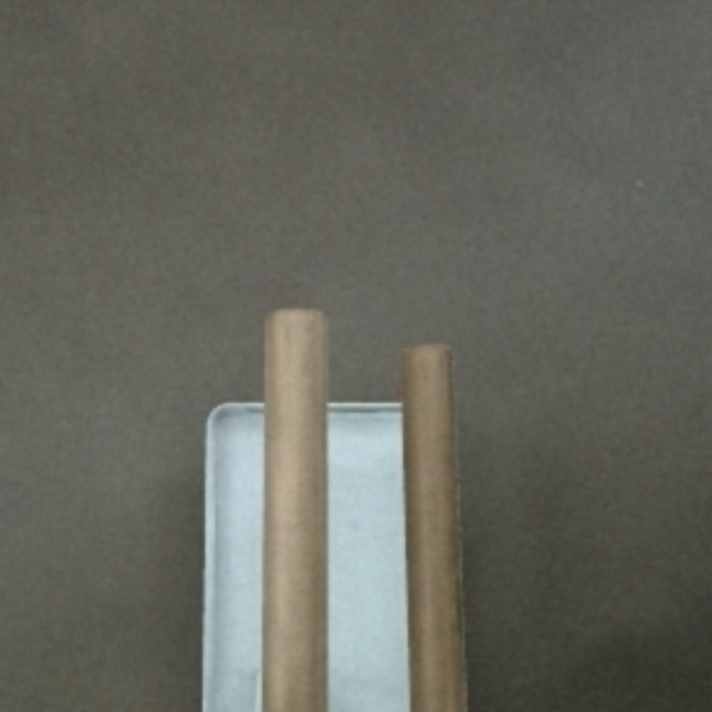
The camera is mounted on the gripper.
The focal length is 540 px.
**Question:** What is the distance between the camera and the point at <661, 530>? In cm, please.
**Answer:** About 33.9 cm.

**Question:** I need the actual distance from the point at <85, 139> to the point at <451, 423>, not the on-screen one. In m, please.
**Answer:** Just about 0.311 m.

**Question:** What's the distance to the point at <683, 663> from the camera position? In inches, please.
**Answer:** Depth: 12.5 in.

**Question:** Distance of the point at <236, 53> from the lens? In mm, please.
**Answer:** 376 mm, roughly.

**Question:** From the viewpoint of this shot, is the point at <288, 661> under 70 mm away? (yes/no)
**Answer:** no

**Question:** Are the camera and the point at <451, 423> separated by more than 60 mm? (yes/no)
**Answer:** yes

